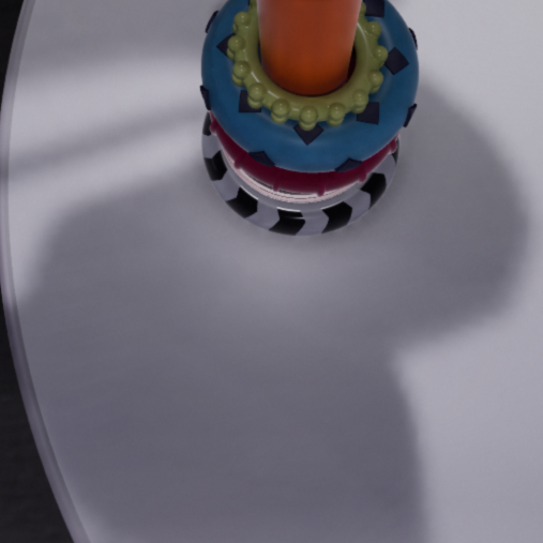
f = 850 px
<question>How far from the camera would you say the yellow-green ring seen at (285, 101) is? Answer in a sentence.</question>
<answer>The distance between the lens and the yellow-green ring seen at (285, 101) is 34.4cm.</answer>
<question>Depth reading at pixel (454, 356)? Tell me briefly.</question>
<answer>The estimated depth of pixel (454, 356) from the camera is 44.3cm.</answer>
<question>How far from the camera would you say pixel (29, 122) is? Answer in a sentence.</question>
<answer>The distance between the camera and pixel (29, 122) comes out to 47.6cm.</answer>
<question>what is distance of pixel (516, 503) to the camera
Tell me briefly.</question>
<answer>In camera coordinates, pixel (516, 503) has a depth of 42.4cm.</answer>
